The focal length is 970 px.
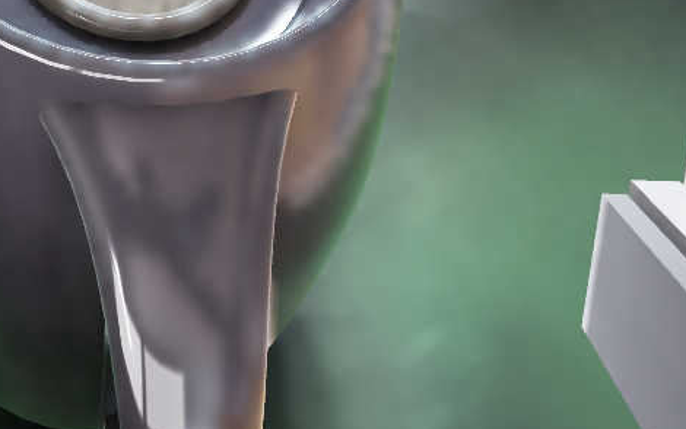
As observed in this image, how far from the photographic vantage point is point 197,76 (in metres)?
0.130

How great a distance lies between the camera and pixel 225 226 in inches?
5.29

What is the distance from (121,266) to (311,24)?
1.68 inches

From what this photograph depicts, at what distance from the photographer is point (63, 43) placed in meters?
0.150

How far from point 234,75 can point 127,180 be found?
0.020m

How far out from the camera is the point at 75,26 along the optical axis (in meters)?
0.152

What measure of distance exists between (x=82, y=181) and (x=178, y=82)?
0.019 m

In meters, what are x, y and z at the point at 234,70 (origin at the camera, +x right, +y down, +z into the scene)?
(-0.015, -0.019, 0.132)

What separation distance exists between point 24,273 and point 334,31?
0.068 meters

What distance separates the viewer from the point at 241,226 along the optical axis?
13.6 cm

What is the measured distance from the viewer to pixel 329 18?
0.452ft

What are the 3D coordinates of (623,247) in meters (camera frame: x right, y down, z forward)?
(0.021, 0.002, 0.073)

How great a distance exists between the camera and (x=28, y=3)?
151mm

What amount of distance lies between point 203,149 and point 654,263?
0.257 feet

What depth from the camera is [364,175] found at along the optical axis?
19.4 cm

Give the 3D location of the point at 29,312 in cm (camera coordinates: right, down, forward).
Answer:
(-5.7, 1.8, 17.5)

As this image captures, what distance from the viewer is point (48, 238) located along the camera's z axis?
0.153 m
